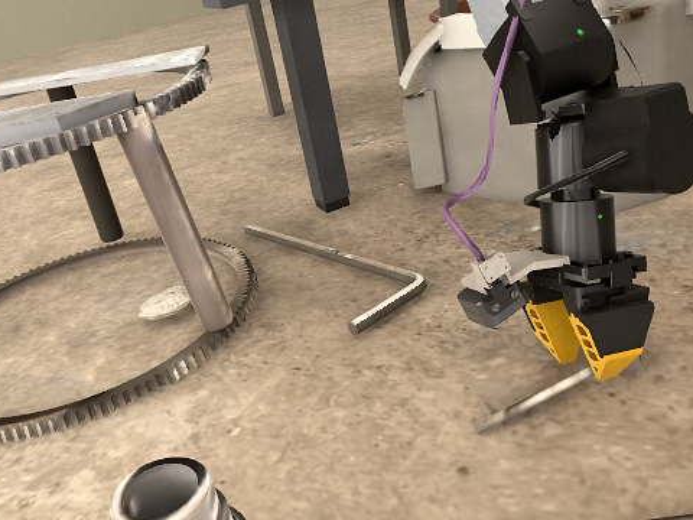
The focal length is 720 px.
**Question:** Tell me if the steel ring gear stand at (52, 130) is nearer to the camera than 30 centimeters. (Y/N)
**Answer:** N

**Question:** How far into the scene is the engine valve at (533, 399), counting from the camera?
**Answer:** 57.4 centimeters

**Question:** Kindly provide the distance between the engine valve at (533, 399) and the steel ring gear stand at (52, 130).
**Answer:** 45.0 centimeters

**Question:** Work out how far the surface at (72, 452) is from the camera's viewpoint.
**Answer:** 64.1 centimeters

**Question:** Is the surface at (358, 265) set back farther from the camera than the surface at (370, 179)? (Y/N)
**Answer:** N

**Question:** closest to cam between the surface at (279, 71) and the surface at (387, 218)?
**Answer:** the surface at (387, 218)

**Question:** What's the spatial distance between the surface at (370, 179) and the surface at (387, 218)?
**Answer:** 16.6 centimeters

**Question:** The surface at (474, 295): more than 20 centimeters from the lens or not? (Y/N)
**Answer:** Y

